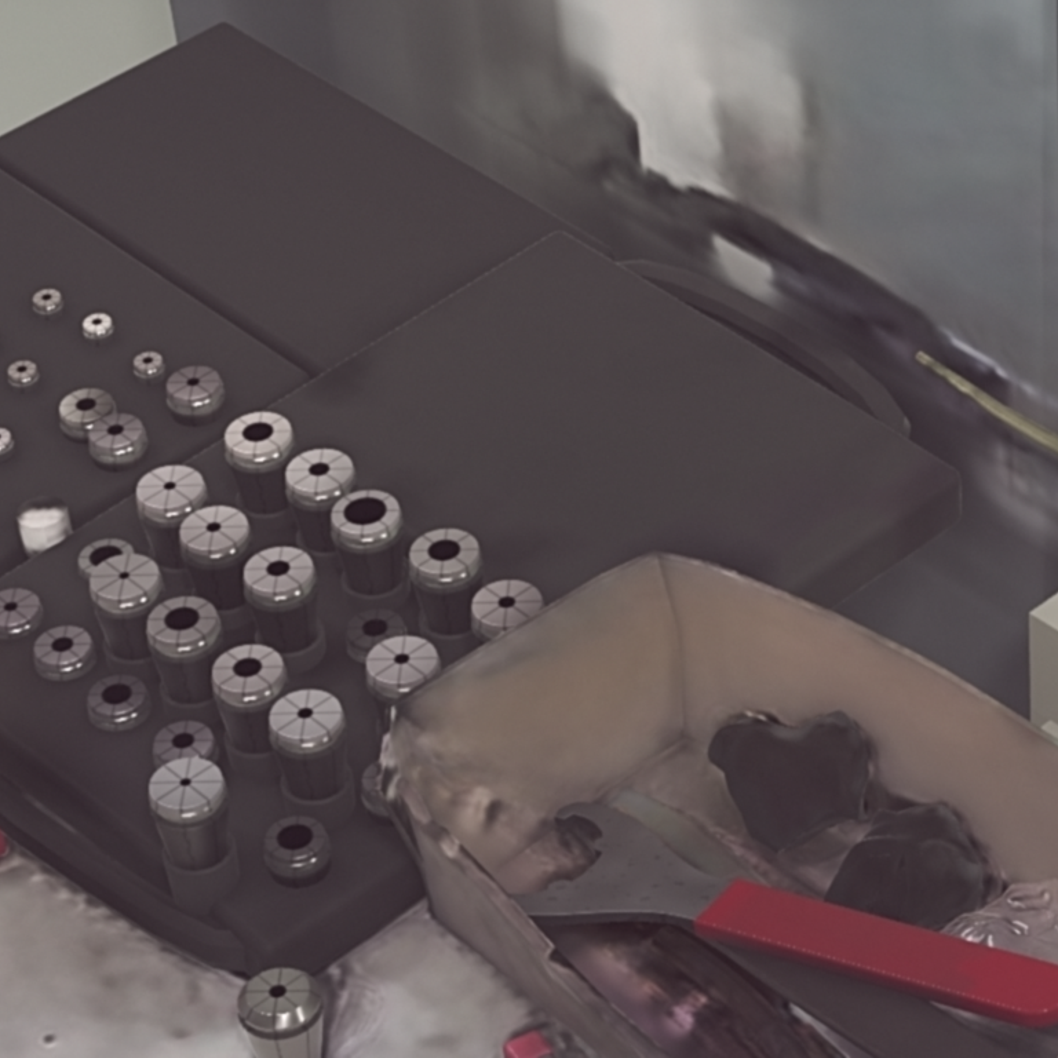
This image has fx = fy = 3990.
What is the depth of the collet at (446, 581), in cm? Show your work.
Actual span ≈ 4.3 cm
Endpoints: (446, 529), (446, 635)
Span in the image = 635 - 529 = 106 px
Distance from the camera = focal length × actual span / span in the image = 3990 × 4.3 / 106 = 161.9 cm
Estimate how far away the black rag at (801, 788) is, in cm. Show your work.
Actual span ≈ 4.7 cm
Endpoints: (776, 724), (818, 833)
Span in the image = √((818 - 776)² + (833 - 724)²) = 117 px
Distance from the camera = focal length × actual span / span in the image = 3990 × 4.7 / 117 = 160.3 cm
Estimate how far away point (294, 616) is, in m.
1.602
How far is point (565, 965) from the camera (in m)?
1.430
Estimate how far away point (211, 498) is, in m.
1.709
